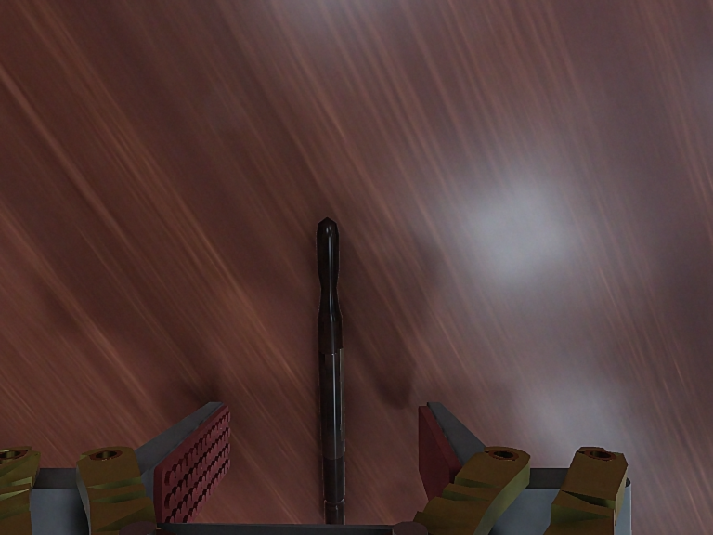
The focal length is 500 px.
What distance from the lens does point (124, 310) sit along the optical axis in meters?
0.176

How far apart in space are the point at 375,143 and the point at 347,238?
0.106 feet

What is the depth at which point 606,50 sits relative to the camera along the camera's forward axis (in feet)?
0.489

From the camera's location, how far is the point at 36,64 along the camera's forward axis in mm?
150

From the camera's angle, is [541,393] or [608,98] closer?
[608,98]

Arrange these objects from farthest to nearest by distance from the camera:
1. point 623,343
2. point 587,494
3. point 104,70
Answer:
point 623,343
point 104,70
point 587,494

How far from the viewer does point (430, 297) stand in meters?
0.174

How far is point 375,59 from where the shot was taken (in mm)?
150

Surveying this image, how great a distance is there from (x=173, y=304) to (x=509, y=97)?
131mm

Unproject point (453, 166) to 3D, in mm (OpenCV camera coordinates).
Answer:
(31, -32, 160)

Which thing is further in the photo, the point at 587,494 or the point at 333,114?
the point at 333,114

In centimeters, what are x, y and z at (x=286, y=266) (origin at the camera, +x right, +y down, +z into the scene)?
(-2.4, 0.0, 17.1)

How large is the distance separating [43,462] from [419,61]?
0.671ft

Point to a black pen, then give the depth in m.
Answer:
(330, 384), 0.175 m

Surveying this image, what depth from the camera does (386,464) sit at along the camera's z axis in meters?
0.197

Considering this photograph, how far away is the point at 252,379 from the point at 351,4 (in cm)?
13.0

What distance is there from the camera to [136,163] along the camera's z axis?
0.160m

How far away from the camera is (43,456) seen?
19.6 centimetres
